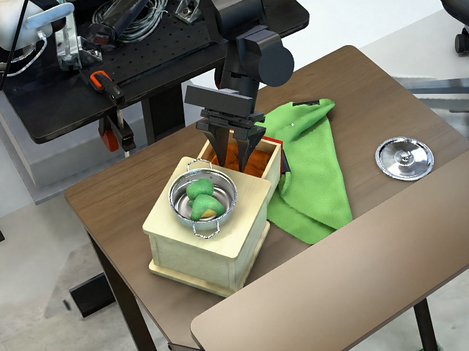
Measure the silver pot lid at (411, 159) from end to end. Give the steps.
Real span ≈ 9.8 cm
Edges: (375, 159), (433, 159)
Apparent span = 433 - 375 = 58 px
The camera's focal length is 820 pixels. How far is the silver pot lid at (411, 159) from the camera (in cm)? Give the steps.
Depth = focal length * real span / apparent span = 820 * 9.8 / 58 = 138.6 cm
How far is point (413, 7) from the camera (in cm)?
278.9
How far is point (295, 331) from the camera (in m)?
1.05
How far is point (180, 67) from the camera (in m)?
1.55
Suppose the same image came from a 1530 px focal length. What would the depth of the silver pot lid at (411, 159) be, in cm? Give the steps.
Depth = focal length * real span / apparent span = 1530 * 9.8 / 58 = 258.5 cm
